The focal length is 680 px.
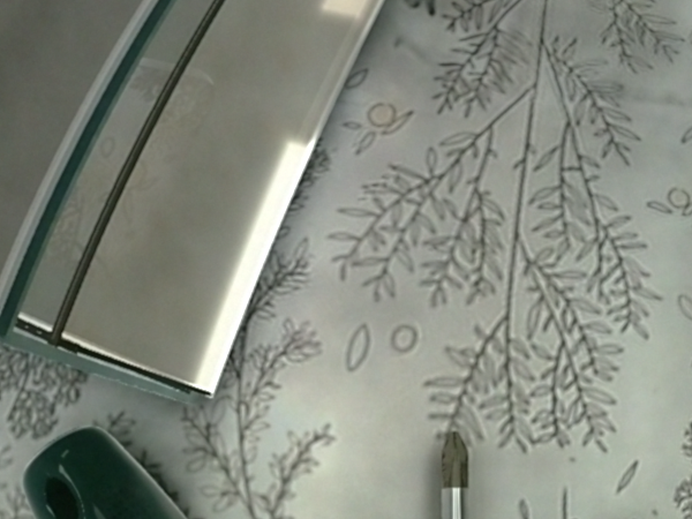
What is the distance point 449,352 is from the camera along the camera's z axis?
161mm

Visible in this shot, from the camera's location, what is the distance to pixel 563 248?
0.165 metres

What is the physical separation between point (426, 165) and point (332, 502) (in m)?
0.089

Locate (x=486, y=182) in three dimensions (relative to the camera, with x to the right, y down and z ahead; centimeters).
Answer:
(3.6, -2.0, 17.3)

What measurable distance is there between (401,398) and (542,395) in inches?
1.34

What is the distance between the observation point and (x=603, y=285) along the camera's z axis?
160mm

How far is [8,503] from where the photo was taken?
0.164m

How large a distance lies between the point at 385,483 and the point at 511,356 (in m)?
0.043

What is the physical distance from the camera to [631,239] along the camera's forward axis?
16.3 cm

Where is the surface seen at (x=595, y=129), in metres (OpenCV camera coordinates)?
(0.067, -0.037, 0.174)

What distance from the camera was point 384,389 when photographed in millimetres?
160

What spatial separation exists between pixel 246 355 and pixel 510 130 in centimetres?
9.1

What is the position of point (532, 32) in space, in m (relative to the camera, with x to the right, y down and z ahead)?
(0.053, -0.068, 0.186)

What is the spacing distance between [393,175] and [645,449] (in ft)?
0.311

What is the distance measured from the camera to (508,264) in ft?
0.543

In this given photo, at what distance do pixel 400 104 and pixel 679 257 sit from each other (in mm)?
86

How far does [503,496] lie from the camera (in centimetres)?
14.8

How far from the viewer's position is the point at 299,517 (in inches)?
6.03
